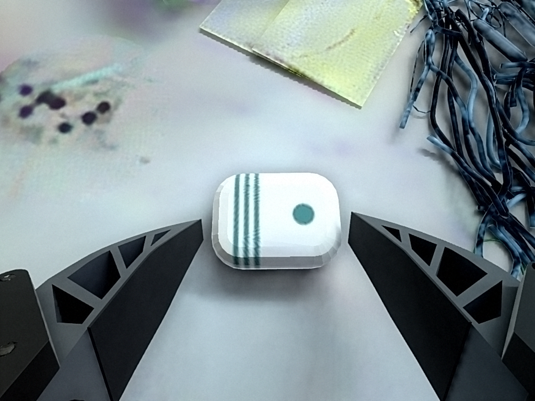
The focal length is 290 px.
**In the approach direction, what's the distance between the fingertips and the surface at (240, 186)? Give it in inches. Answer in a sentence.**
Counting only the direction the gripper points, the surface at (240, 186) is ahead of the jaw tips by 0.5 inches.

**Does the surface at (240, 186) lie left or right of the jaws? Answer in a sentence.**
To reach the surface at (240, 186), the hand has to go left.

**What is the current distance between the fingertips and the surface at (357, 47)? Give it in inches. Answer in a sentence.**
From the fingertips, the distance to the surface at (357, 47) comes to 5.2 inches.

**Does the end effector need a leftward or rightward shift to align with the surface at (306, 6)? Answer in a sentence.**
For alignment with the surface at (306, 6), the direction of travel is right.

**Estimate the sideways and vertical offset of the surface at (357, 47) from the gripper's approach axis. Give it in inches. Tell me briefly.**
Go 2.1 inches to the right and 3.2 inches up.

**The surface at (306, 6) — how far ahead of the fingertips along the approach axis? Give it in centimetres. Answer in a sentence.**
Moving straight along its axis, the tool tip reaches the level of the surface at (306, 6) after 11.1 centimetres.

